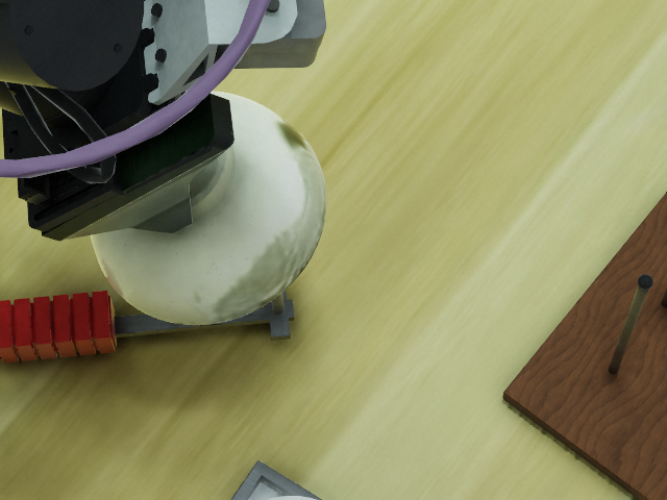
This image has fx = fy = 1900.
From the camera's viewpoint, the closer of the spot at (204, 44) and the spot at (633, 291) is the spot at (204, 44).
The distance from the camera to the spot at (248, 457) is 37.8 inches.
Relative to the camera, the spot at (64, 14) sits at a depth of 24.7 inches.
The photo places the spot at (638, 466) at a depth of 37.2 inches.
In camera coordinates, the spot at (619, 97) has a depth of 40.9 inches.
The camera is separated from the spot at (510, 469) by 37.6 inches.
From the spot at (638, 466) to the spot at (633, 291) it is 3.7 inches.
